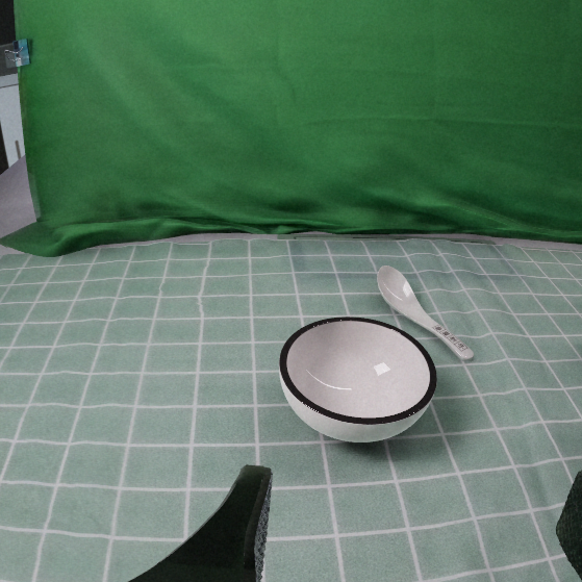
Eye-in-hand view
The width across the white bowl near 329,394 works out to 4.3in.
The segment joining the white bowl near 329,394 and the white spoon near 390,284 has a length of 6.7in.
